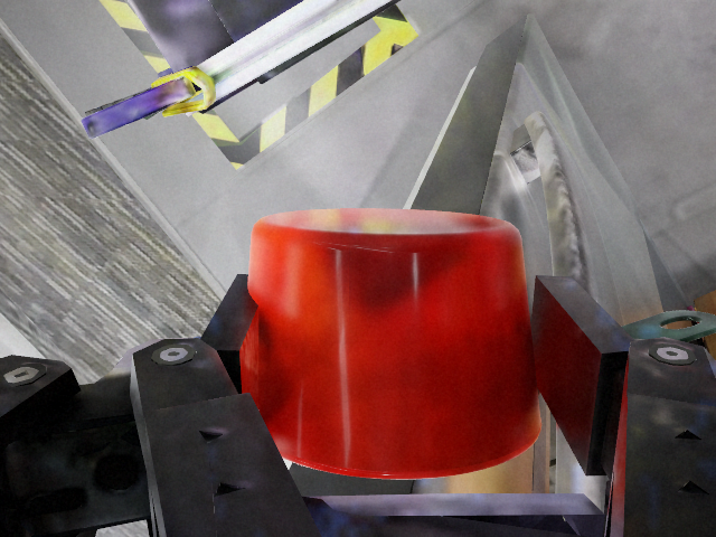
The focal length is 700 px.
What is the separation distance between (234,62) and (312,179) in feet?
3.312

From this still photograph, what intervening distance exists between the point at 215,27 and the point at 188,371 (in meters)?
0.443

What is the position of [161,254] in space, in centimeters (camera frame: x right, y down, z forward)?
(-46.9, -3.3, 165.9)

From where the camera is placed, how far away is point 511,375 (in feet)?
0.387

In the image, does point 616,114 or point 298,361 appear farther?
point 616,114

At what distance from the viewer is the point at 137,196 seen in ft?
5.240

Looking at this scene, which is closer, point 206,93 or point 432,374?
point 432,374

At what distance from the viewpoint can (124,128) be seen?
152.6 cm

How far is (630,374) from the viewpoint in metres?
0.088

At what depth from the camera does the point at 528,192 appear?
0.545 metres

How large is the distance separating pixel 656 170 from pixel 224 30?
39.99 inches

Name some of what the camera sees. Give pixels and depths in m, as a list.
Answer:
- red measuring cup (367, 291): 0.109 m

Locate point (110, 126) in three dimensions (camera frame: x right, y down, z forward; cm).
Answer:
(-15.9, -9.1, 44.7)

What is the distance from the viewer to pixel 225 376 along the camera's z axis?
88 millimetres

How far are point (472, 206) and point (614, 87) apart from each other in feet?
2.981

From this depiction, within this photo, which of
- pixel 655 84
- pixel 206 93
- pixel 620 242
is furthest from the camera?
pixel 655 84

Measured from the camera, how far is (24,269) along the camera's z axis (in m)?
1.797

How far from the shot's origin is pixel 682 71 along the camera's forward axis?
118.7cm
